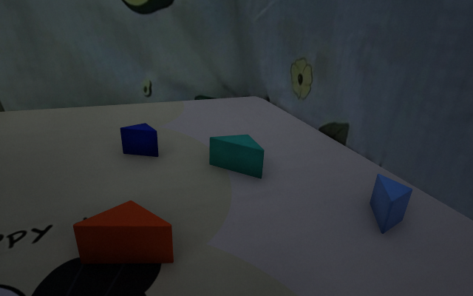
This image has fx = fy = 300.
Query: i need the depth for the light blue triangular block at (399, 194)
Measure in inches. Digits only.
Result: 8.2
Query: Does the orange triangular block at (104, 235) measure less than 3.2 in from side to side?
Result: yes
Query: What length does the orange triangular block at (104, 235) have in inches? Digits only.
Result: 2.1
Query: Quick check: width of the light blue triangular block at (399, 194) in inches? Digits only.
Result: 1.1
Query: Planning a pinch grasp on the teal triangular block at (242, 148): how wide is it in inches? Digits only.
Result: 1.4
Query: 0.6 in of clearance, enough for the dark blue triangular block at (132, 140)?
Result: no
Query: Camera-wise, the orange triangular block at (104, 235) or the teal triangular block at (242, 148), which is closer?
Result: orange triangular block
